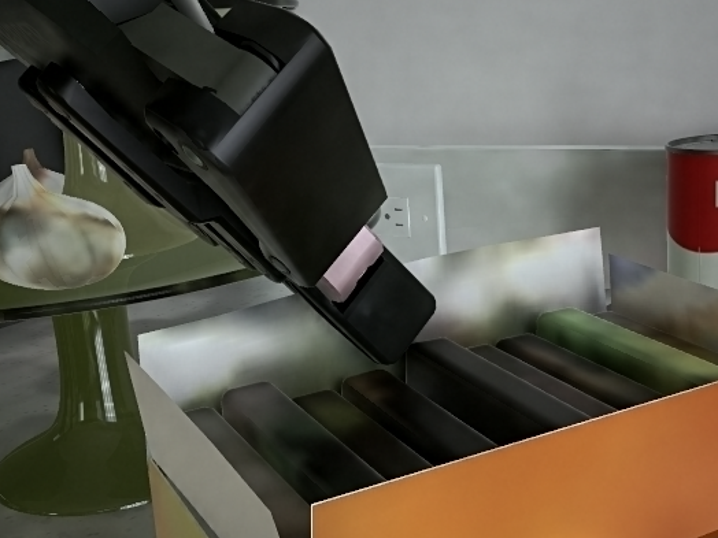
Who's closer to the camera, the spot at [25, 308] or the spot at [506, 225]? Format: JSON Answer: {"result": "spot at [25, 308]"}
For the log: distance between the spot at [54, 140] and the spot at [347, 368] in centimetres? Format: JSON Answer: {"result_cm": 59.3}
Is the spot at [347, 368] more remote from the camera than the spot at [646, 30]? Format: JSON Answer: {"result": false}
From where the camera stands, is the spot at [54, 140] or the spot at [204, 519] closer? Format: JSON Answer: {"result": "spot at [204, 519]"}
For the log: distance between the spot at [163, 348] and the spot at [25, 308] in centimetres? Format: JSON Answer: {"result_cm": 12.3}
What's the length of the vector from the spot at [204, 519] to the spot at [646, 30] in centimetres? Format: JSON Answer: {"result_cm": 56.9}
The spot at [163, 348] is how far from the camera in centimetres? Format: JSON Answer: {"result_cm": 21.9}
